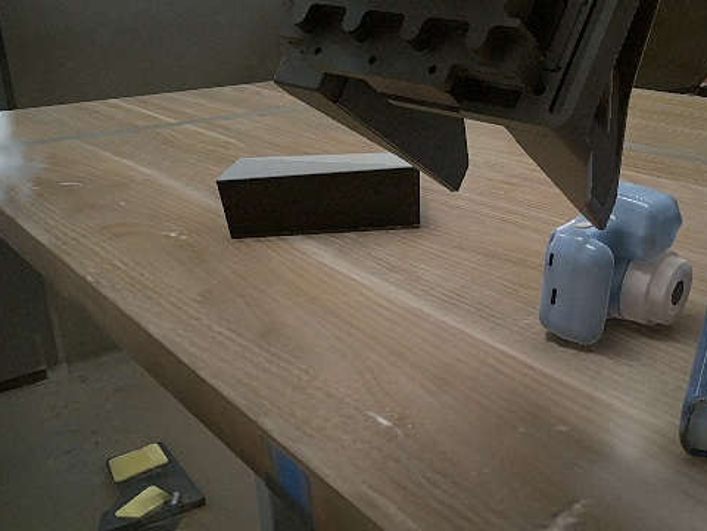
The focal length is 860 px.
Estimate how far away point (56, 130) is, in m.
0.860
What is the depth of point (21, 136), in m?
0.834
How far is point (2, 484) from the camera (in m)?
1.796
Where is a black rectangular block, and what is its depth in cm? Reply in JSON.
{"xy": [257, 196], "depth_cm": 51.3}
